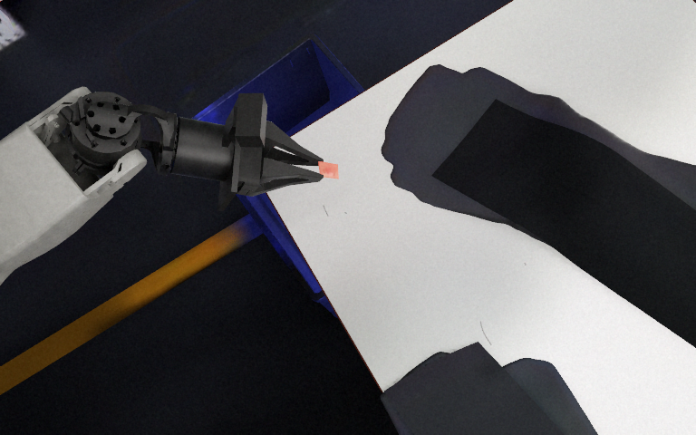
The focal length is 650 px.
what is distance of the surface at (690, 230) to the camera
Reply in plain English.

Roughly 657 mm.

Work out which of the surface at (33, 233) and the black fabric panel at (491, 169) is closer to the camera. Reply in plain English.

The surface at (33, 233) is nearer the lens.

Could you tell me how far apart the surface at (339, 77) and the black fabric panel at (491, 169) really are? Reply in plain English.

Around 768 mm.

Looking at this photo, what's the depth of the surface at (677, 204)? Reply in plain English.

Depth: 669 mm.

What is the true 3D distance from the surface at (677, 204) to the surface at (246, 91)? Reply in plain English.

roughly 1003 mm

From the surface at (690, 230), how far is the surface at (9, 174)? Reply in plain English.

~656 mm

